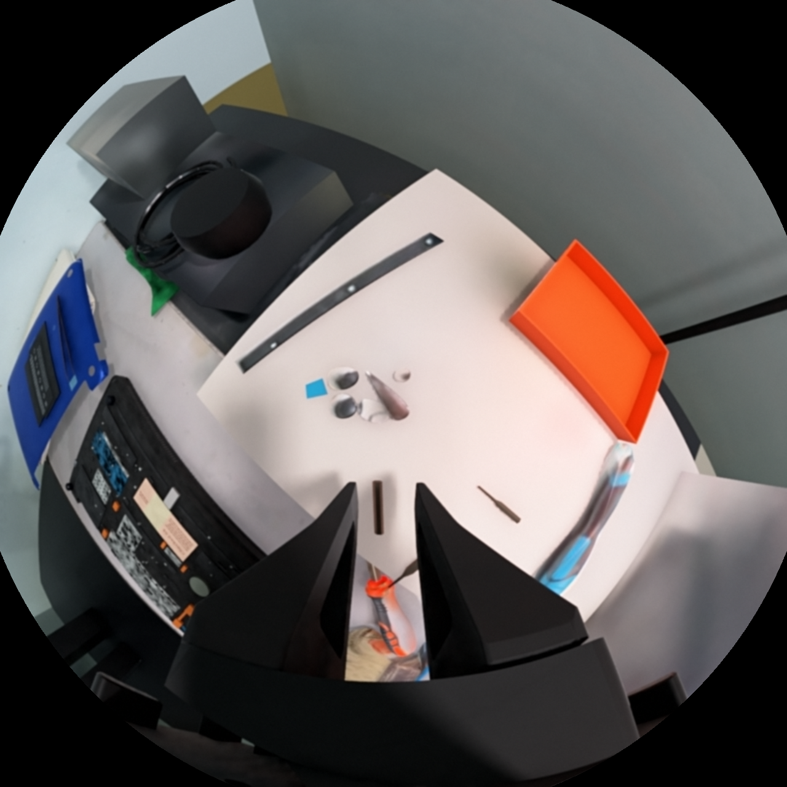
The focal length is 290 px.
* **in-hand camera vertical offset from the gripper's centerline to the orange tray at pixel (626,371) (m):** up: 0.033
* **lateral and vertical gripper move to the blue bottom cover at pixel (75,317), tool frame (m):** left: 0.326, up: 0.083
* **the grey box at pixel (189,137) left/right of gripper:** left
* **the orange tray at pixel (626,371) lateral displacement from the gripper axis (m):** right: 0.149
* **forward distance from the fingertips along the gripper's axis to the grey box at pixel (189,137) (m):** 0.143
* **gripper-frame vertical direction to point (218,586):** down
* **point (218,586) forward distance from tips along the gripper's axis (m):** 0.013
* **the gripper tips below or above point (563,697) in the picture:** above
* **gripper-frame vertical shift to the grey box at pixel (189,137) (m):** up: 0.228
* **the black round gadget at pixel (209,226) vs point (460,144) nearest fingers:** black round gadget at pixel (209,226)
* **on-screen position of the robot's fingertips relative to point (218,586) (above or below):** above
